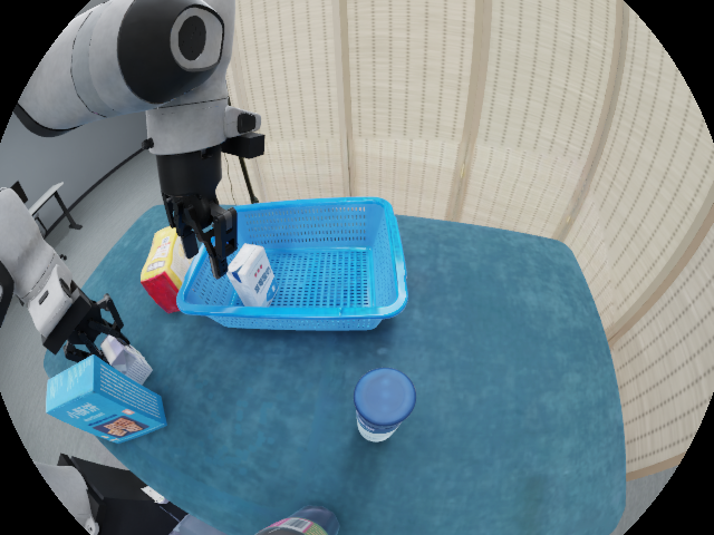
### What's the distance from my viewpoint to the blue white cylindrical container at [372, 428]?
About 201 mm

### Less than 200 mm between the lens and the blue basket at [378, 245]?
No

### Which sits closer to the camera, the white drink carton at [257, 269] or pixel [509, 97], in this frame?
The white drink carton at [257, 269]

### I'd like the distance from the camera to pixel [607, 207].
About 568 mm

